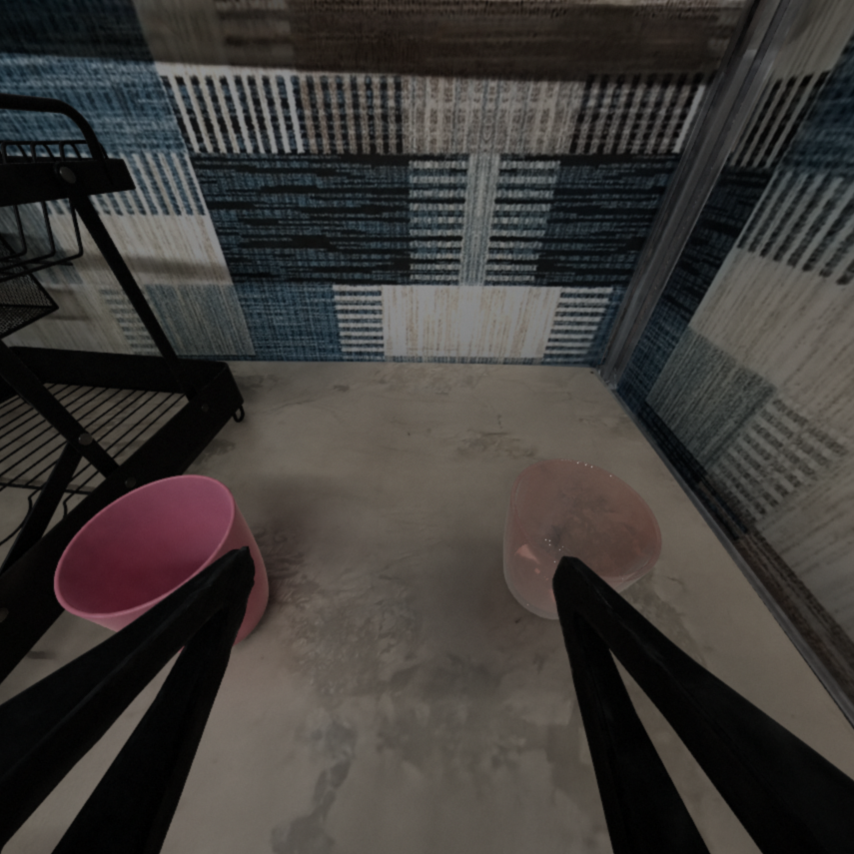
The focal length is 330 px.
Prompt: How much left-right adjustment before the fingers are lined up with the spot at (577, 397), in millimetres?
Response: 213 millimetres right, roughly.

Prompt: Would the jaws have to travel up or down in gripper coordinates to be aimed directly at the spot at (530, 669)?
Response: You'd move down.

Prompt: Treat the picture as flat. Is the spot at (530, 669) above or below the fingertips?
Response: In the picture, the spot at (530, 669) is below the fingertips.

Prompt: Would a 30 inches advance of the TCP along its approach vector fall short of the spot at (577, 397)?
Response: No.

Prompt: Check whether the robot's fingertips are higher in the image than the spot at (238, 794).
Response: Yes.

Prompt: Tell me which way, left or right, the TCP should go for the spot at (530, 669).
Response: Right, no doubt.

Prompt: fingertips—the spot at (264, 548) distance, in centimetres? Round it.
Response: I'd put it at 22 centimetres.

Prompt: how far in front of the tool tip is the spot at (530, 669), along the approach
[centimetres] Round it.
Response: 4 centimetres or so.

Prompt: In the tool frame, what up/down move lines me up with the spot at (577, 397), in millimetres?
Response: Move the gripper 94 millimetres down.

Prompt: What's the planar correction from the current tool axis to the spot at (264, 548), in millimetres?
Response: It's 125 millimetres left and 138 millimetres down.

